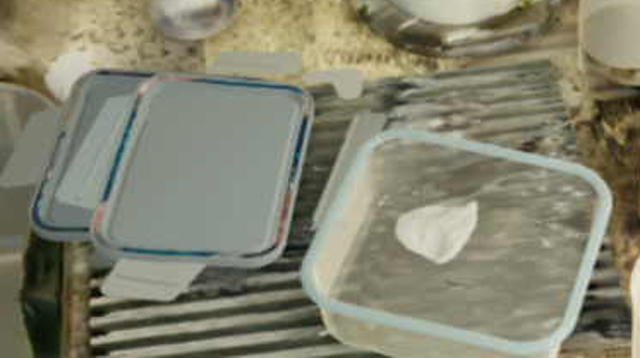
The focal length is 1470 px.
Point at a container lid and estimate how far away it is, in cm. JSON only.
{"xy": [244, 148], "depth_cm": 111.2}
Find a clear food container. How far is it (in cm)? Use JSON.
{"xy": [555, 240], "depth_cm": 106.4}
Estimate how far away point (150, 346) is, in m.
1.009
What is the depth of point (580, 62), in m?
1.199
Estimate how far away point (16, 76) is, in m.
1.229
